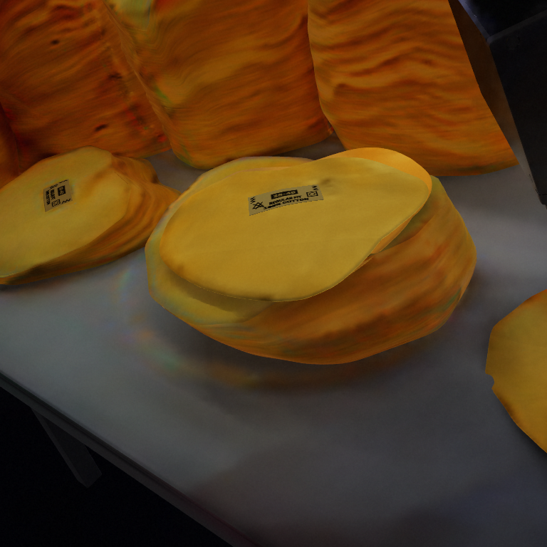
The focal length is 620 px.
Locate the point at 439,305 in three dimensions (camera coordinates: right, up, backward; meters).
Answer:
(0.103, -0.020, -0.385)

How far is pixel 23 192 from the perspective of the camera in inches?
24.88

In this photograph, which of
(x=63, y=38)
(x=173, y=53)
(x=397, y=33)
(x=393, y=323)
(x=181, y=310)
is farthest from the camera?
(x=63, y=38)

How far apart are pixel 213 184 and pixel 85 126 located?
0.312 metres

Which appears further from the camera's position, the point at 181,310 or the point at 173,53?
the point at 173,53

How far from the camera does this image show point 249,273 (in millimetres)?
376

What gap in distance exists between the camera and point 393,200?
1.277 feet

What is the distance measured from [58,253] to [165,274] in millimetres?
170

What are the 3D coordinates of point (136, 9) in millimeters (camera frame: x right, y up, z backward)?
(-123, 236, -554)

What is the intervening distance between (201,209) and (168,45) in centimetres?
19.7

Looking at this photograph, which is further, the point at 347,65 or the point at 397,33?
the point at 347,65

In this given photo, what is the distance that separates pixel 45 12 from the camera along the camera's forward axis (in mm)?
653

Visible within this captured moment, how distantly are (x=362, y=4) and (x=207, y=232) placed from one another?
0.232 meters

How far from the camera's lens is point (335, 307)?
0.359 meters

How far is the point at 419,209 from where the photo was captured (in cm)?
38.1

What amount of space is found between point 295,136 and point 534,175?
0.406m

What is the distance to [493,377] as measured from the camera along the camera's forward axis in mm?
367

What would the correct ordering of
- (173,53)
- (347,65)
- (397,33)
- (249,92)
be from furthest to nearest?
1. (249,92)
2. (173,53)
3. (347,65)
4. (397,33)

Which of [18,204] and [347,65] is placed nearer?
[347,65]

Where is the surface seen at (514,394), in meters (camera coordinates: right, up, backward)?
(0.136, -0.069, -0.350)

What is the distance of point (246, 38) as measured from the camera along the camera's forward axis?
1.866 ft

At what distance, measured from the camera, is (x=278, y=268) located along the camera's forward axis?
368 millimetres

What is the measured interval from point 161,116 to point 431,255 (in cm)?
39.4
